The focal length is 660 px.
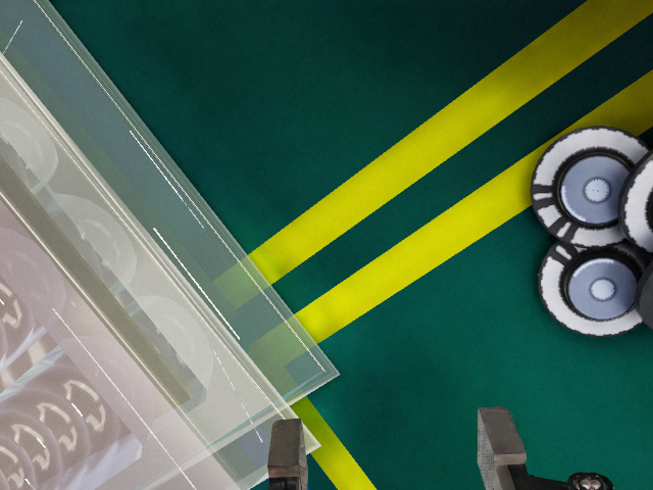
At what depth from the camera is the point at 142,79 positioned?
25.6cm

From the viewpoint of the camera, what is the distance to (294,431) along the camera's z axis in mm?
170

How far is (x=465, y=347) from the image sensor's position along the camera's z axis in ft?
0.831

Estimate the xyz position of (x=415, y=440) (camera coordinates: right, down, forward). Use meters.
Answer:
(0.036, 0.080, 0.270)

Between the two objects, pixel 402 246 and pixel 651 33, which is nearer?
pixel 651 33

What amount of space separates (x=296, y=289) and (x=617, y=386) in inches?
4.93

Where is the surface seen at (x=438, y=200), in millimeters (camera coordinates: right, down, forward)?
(40, -16, 240)

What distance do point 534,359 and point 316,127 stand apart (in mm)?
119

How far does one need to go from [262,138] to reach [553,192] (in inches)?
4.20

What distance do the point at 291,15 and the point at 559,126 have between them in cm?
10.1

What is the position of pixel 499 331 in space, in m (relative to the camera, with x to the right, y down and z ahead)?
(0.065, 0.032, 0.248)

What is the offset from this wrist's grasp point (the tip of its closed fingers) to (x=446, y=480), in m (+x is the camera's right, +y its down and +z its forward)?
(0.032, 0.043, 0.098)

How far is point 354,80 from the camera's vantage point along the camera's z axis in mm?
236

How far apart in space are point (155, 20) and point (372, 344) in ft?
0.491

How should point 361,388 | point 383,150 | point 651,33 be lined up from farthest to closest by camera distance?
point 361,388, point 383,150, point 651,33

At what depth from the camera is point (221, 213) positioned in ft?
0.865

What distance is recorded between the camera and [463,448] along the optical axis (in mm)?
266

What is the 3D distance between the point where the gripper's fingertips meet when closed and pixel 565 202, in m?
0.101

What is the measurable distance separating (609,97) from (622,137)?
0.046 feet

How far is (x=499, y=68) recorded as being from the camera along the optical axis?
0.222m

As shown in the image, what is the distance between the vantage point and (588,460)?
253 millimetres

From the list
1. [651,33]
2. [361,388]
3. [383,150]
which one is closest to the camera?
[651,33]

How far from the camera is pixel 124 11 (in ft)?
0.821

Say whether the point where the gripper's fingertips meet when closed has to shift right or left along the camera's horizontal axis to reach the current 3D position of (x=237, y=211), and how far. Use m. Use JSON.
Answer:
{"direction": "left", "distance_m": 0.053}

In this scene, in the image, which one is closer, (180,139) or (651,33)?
(651,33)

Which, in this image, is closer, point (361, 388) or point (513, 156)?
point (513, 156)

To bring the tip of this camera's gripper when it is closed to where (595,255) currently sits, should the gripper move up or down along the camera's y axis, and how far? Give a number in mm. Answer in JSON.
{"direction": "up", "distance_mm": 50}
